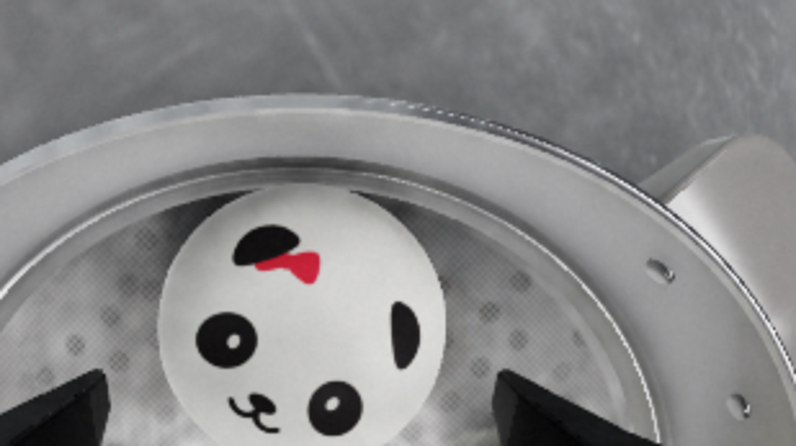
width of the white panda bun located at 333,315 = 64 mm
